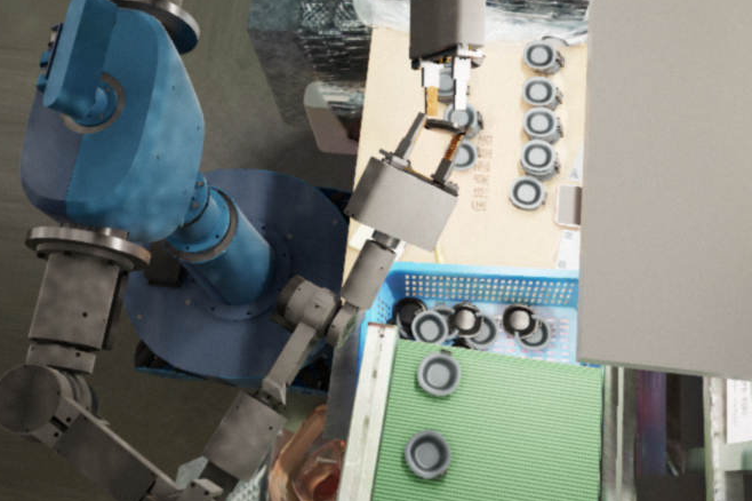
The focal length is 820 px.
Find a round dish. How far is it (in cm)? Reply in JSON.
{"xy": [517, 318], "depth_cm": 141.1}
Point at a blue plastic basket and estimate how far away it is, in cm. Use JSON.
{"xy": [396, 288], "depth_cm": 141.2}
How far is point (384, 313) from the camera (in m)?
1.393
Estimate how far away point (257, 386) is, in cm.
203.2
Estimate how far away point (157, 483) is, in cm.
96.2
